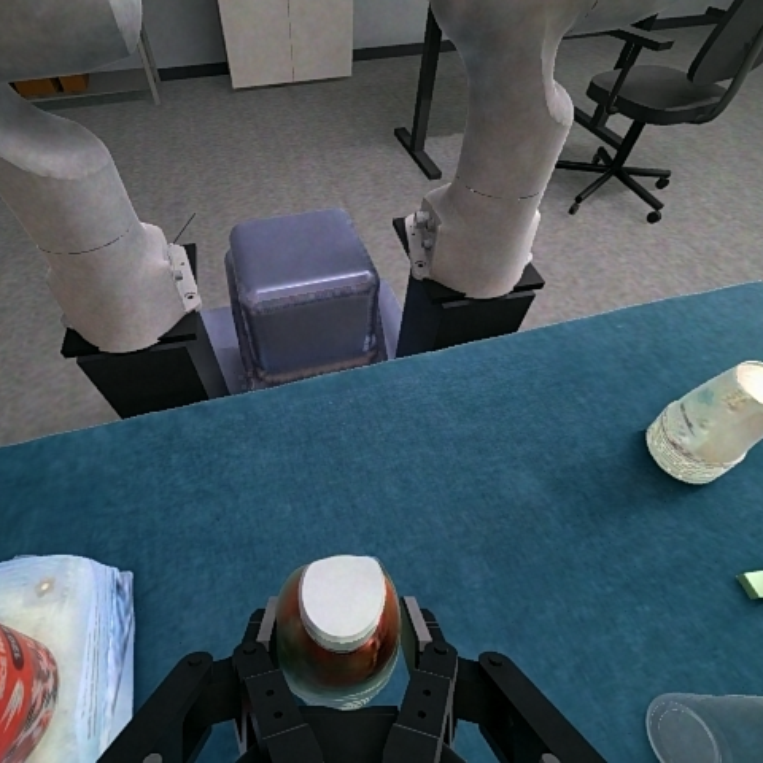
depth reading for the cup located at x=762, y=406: 33.9 cm
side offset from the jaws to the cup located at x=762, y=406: 34.9 cm right
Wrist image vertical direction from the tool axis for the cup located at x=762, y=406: up
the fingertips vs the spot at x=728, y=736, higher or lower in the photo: higher
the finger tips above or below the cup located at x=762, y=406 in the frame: below
